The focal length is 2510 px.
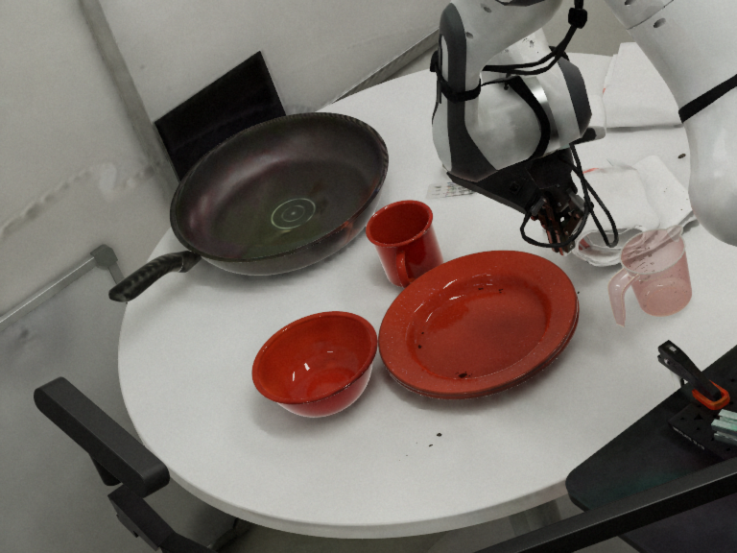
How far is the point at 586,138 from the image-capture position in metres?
2.971

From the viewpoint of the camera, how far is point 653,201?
10.718 feet

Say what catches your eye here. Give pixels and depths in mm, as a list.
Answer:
- utensil (456,193): 3426 mm
- red mug (406,231): 3344 mm
- red bowl (313,383): 3212 mm
- red plate (431,341): 3197 mm
- black frying pan (230,195): 3569 mm
- translucent pink container (656,288): 3078 mm

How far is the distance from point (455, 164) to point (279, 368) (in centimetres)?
49.0

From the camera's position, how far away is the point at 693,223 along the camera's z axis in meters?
3.240

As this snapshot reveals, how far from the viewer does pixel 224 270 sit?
345.2 centimetres

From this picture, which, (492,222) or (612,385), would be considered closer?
(612,385)

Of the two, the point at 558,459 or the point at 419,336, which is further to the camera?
the point at 419,336

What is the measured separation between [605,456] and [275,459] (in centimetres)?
50.8

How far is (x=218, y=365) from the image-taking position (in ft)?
10.835

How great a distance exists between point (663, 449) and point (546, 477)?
23.1cm

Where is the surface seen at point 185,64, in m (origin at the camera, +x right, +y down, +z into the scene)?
(-0.274, -0.318, 3.772)

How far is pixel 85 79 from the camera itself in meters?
3.690

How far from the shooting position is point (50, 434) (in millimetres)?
3870

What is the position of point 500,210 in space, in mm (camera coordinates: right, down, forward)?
(177, -88, 3374)

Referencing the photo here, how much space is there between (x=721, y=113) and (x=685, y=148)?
3.066ft

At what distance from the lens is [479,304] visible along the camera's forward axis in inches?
126.83

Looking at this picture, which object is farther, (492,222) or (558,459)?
(492,222)
